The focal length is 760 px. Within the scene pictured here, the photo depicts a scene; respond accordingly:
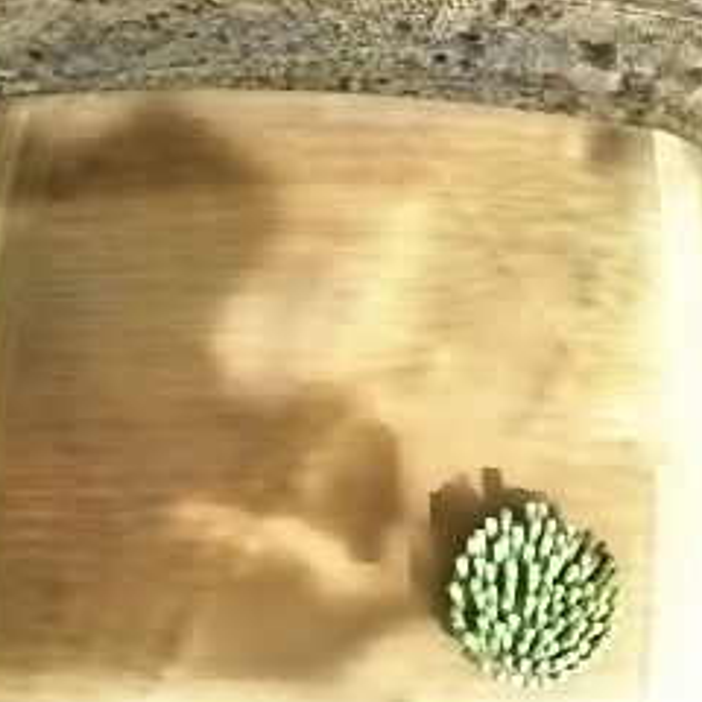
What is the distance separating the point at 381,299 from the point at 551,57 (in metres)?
0.159

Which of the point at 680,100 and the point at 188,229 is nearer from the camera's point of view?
the point at 188,229

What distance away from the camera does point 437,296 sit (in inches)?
12.06

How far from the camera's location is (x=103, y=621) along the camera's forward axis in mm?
268

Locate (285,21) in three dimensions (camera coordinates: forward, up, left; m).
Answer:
(0.333, 0.155, 0.029)

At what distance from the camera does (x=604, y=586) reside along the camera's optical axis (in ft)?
0.817

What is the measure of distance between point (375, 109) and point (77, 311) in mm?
157

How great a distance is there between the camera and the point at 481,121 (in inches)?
13.02

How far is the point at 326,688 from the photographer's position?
0.862 ft

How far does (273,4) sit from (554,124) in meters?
0.137

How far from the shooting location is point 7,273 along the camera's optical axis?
1.006 feet

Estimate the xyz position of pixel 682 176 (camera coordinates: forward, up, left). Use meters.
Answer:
(0.327, 0.085, -0.154)

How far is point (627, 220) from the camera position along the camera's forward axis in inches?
12.57

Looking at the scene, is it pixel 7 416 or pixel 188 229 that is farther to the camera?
pixel 188 229

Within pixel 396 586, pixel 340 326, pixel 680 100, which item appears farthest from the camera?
pixel 680 100

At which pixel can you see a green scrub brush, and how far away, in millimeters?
(548, 583), 237 millimeters

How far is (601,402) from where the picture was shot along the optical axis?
0.971 ft

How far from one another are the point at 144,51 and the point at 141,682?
0.952 ft
